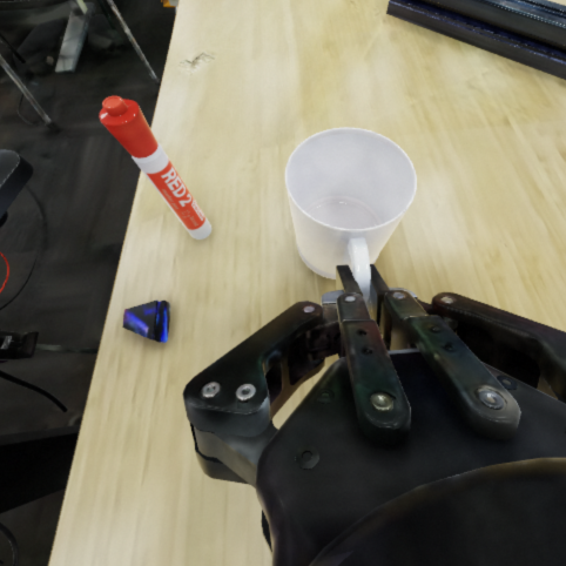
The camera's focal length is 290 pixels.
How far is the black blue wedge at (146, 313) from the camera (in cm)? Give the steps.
Physical size ≈ 2.2 cm
Edges: (145, 336), (148, 302)
Size in the image = √((148 - 145)² + (336 - 302)²) = 34 px
Distance = focal length · physical size / size in the image = 290 · 2.2 / 34 = 18.8 cm
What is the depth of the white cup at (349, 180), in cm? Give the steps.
Physical size ≈ 10.1 cm
Edges: (310, 268), (372, 131)
Size in the image = √((372 - 310)² + (268 - 131)²) = 150 px
Distance = focal length · physical size / size in the image = 290 · 10.1 / 150 = 19.5 cm
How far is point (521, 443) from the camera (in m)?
0.06
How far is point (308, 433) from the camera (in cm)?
6.8
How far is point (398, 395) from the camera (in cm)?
6.9
